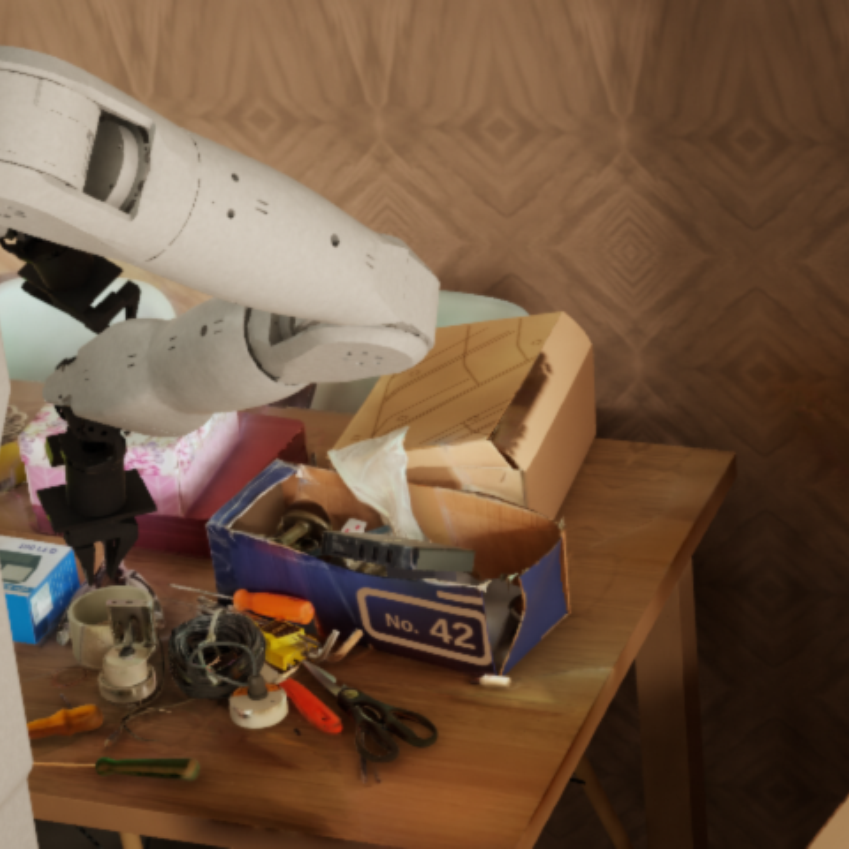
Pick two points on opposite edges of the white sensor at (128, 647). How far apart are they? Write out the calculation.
True span ~ 10.4 cm
Edges: (126, 703), (130, 599)
Span in pixels = sqrt((130 - 126)**2 + (703 - 599)**2) = 104 px
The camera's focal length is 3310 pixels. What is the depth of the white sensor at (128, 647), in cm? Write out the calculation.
Depth = focal length * true span / span in pixels = 3310 * 10.4 / 104 = 331.0 cm
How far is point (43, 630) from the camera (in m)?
3.409
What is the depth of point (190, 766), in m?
3.139
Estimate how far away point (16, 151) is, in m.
2.421
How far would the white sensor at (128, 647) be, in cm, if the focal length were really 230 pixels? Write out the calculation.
Depth = focal length * true span / span in pixels = 230 * 10.4 / 104 = 23.0 cm
